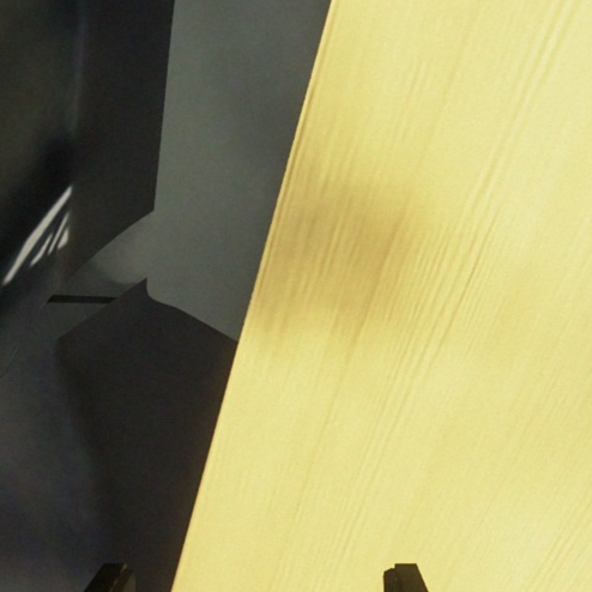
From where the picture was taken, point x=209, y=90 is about 1.08 m away.
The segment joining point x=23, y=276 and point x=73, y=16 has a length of 0.34 m.
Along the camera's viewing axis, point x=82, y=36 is 0.79 m out.
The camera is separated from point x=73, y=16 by 0.76 m.
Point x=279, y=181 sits 1.11 m from the camera.
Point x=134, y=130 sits 1.01 m from the camera.
